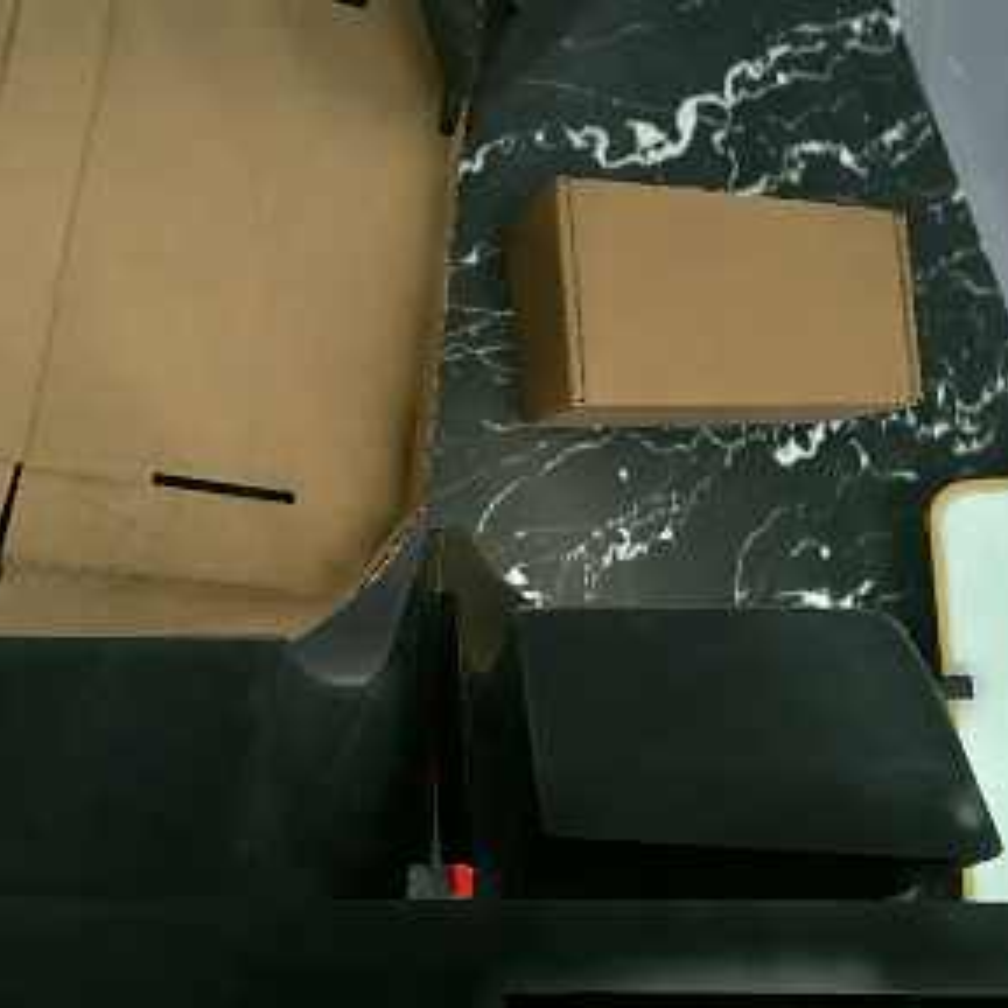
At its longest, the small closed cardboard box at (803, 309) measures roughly 19.1 cm.
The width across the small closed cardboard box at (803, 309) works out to 9.9 cm.
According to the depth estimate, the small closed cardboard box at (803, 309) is 31.5 cm from the camera.
